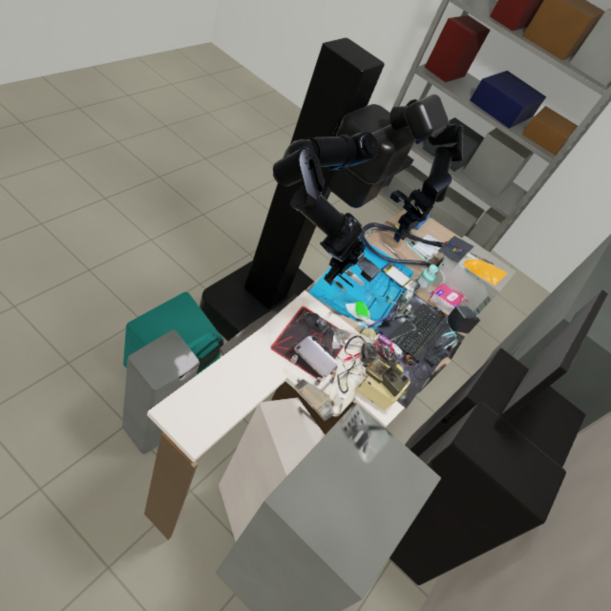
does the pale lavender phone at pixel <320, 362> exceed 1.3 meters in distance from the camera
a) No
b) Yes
b

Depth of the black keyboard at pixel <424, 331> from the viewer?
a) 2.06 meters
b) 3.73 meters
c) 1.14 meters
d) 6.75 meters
a

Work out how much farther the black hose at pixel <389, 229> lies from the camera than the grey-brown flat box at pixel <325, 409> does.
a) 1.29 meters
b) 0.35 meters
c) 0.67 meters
c

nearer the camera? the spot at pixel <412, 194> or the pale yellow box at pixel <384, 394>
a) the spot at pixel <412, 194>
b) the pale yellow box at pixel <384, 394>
b

